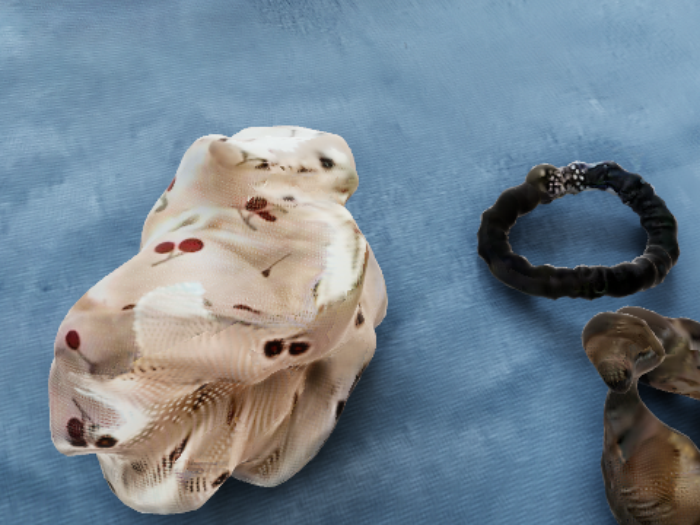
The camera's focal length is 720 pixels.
Operator: Give the depth of the cream spotted scrunchie at (253, 226) relative to the camera. I need it in millimetres.
Robot: 138 millimetres
Operator: depth check: pixel (184, 346) vs pixel (635, 212), which is farther
Robot: pixel (635, 212)
Operator: Is the separation between the black hair tie at (640, 274) and the camera under 90 millimetres? (Y/N)
Robot: N
Operator: I'm checking: pixel (241, 439) further than 60 millimetres from the camera? (Y/N)
Robot: Y
